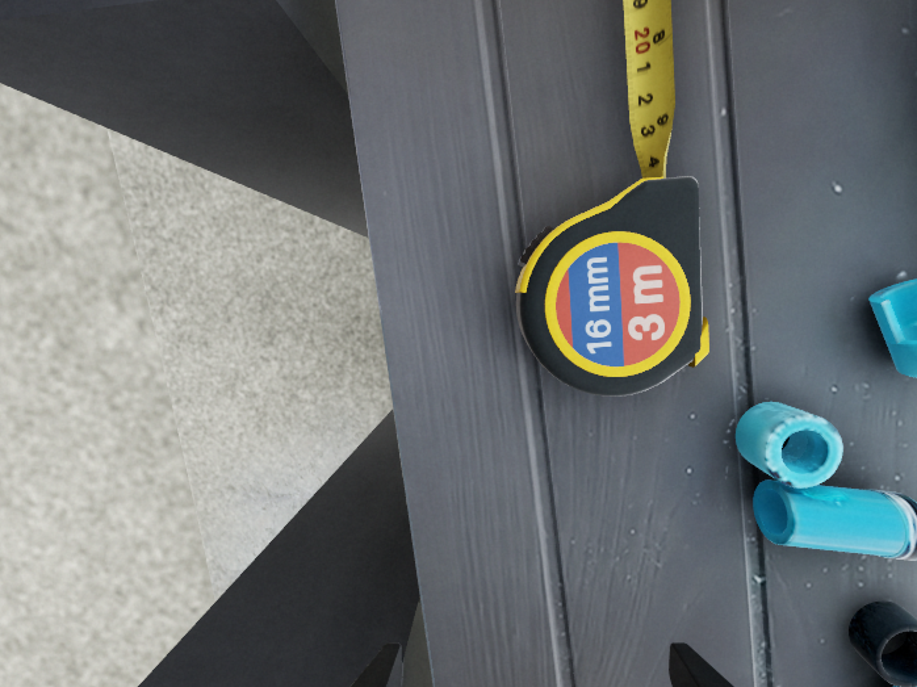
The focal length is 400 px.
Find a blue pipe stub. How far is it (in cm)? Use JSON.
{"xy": [875, 512], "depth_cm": 13.5}
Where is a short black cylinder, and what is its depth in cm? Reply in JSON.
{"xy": [915, 669], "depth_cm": 15.1}
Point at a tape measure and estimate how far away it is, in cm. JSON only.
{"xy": [624, 277], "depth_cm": 11.4}
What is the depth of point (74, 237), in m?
0.857
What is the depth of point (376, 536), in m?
0.318
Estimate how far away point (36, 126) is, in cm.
82.6
